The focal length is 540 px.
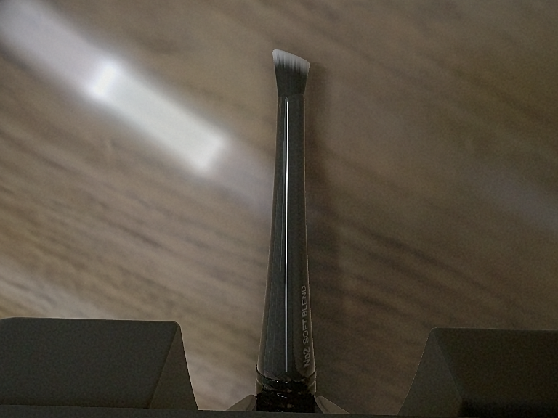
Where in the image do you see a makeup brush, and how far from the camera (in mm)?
[278,390], 143 mm

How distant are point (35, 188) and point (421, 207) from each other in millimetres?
117

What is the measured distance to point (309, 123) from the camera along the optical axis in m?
0.157

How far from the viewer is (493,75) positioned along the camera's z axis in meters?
0.154

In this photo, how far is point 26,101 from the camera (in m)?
0.157

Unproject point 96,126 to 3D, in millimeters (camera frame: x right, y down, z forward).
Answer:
(-54, -24, 158)

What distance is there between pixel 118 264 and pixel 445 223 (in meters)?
0.102

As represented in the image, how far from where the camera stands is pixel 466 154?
15.8 centimetres

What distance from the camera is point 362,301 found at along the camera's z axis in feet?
0.552

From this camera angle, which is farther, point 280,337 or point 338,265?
point 338,265

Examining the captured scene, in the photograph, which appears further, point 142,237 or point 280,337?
point 142,237

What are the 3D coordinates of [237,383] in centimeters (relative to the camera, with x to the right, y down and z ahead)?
(-1.3, 5.7, 17.5)

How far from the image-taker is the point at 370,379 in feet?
0.570

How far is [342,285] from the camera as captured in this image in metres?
0.167

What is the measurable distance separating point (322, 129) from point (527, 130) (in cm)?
6.0

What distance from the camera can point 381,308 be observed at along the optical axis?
0.169 m
